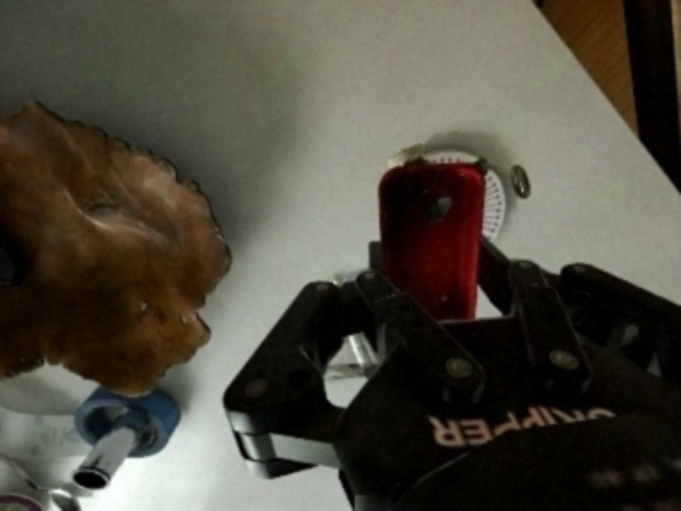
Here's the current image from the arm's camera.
From where the picture was taken, the spoon at (66,503) is about 46.3 cm away.
Of point (344,458) and the wooden plate at (80,311), the shallower in depth is point (344,458).
From the lens, the toy cart at (424,267) is about 16.9 cm away.
Measured from the camera, the shiny metal cylinder at (100,462) is 31.1 cm away.
Relative to the camera, point (187,338) sits at a depth of 27.0 cm.
From the lens, point (399,243) is about 16.5 cm away.
The estimated depth of point (373,167) from the camera is 24.9 cm.
The estimated depth of point (87,368) from the camera is 29.5 cm.
